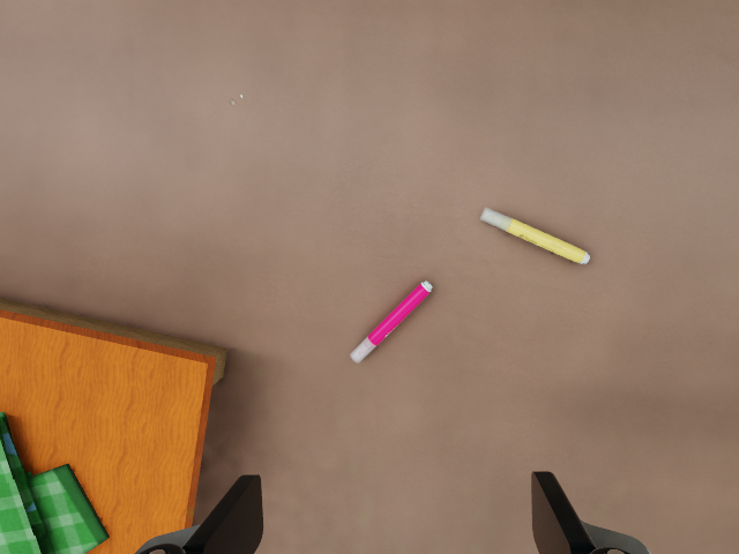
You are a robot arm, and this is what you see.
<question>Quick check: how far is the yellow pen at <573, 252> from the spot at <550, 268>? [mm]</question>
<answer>Around 34 mm, point to point.</answer>
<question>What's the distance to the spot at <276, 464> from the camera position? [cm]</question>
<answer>Close to 61.8 cm.</answer>
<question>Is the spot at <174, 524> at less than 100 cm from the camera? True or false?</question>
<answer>True</answer>
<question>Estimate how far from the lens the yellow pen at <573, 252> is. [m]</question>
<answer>Depth: 0.508 m.</answer>
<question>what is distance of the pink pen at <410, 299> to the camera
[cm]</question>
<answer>About 54.2 cm from the camera.</answer>
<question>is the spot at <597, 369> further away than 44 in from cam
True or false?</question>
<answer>False</answer>
